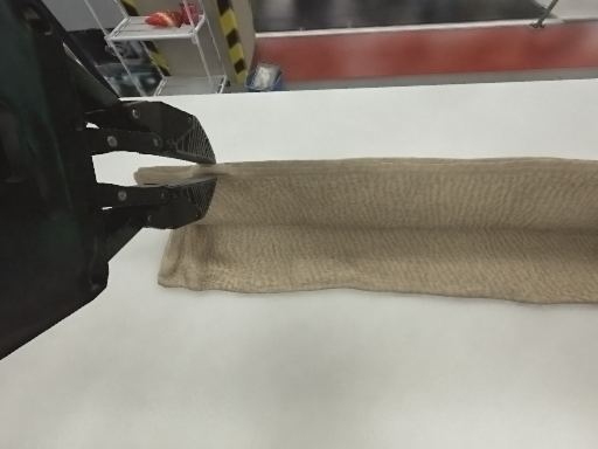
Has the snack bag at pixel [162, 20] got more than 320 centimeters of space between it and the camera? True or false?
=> false
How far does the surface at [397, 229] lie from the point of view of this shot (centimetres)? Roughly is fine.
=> ~26 centimeters
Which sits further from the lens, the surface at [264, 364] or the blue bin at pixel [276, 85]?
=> the blue bin at pixel [276, 85]
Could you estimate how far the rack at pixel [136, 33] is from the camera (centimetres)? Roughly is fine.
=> ~131 centimeters
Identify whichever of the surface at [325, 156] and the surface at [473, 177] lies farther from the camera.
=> the surface at [325, 156]
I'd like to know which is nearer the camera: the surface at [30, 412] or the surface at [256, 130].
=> the surface at [30, 412]
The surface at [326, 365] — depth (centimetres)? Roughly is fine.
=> ~20 centimeters
